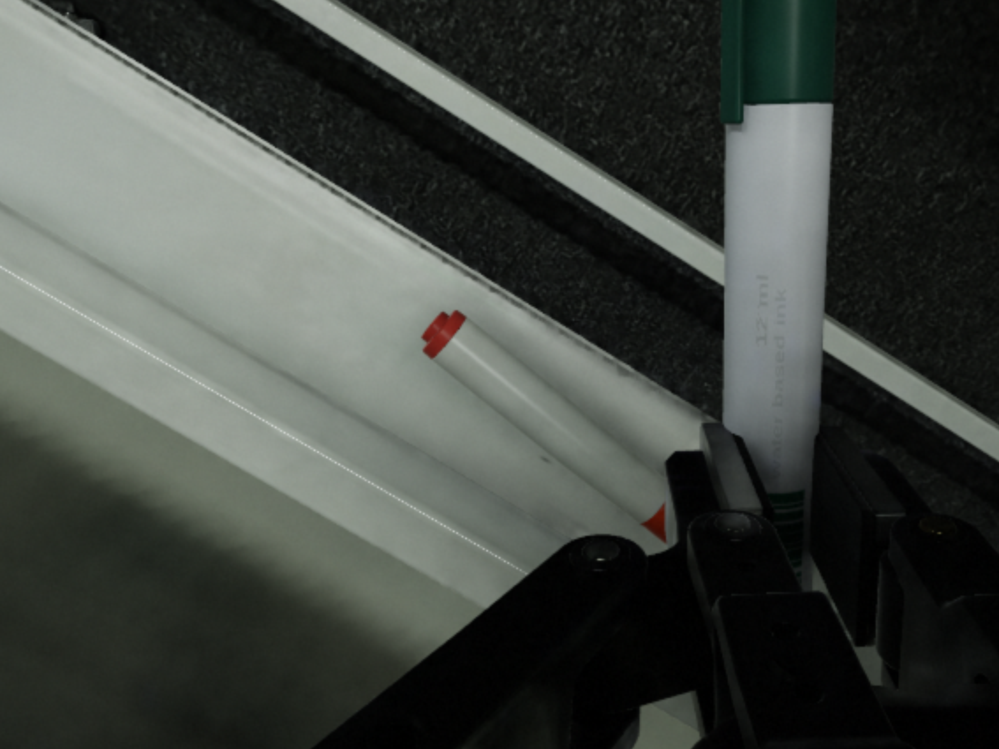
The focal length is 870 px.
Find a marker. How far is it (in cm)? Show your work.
Location: (758, 337)
Endpoints: (724, 342), (822, 346)
Size in the image = √((822 − 724)² + (346 − 342)²) = 98 px
Real size ≈ 1.7 cm
Distance = focal length × real size / size in the image = 870 × 1.7 / 98 = 15.1 cm
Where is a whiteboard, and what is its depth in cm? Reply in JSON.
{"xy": [214, 337], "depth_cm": 29.5}
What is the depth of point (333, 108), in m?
0.949
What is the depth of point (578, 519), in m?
0.311
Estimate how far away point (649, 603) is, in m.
0.111
